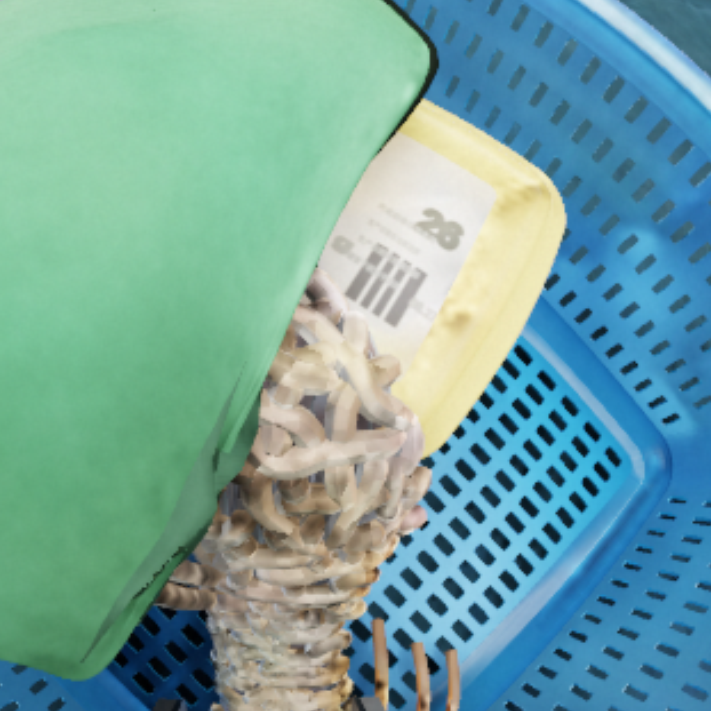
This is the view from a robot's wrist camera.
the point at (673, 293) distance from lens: 156 mm.
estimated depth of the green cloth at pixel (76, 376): 55 mm.
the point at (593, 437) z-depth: 195 mm.
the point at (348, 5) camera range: 101 mm.
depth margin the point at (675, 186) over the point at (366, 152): 39 mm.
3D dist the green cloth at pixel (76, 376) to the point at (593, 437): 182 mm.
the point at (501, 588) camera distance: 169 mm.
